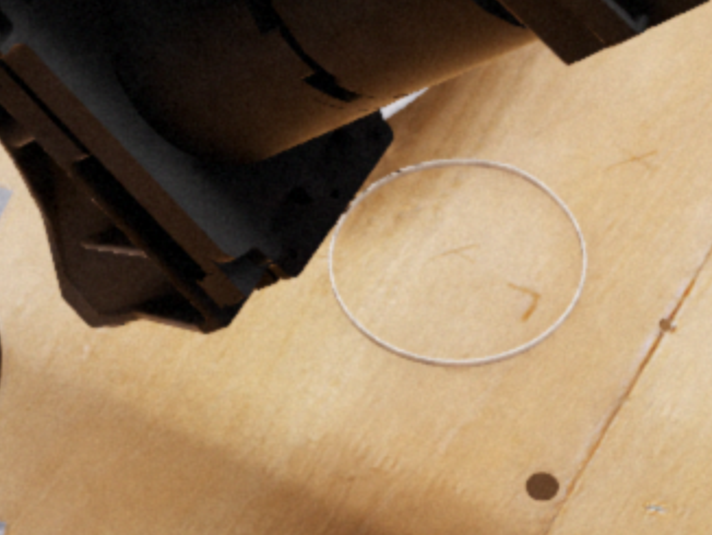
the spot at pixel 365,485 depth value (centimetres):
84
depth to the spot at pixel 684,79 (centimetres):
94
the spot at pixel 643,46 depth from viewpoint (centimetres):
94
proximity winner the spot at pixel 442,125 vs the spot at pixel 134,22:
spot at pixel 134,22
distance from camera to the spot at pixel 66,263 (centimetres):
70
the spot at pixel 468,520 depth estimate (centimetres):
84
